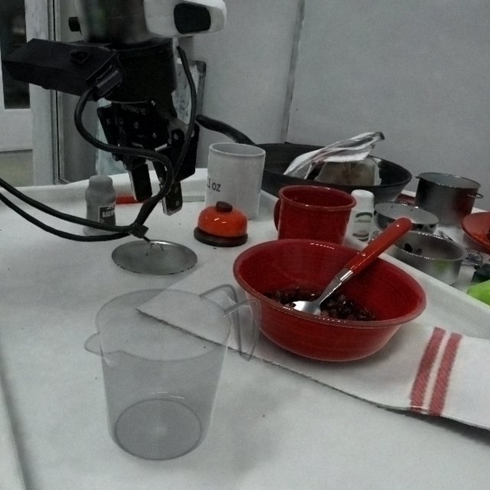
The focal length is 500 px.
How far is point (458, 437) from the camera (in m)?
0.350
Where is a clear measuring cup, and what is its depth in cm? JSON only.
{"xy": [158, 334], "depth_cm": 34.6}
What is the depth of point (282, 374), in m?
0.399
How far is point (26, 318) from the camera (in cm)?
43.9
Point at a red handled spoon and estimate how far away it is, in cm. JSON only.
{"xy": [380, 245], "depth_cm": 48.3}
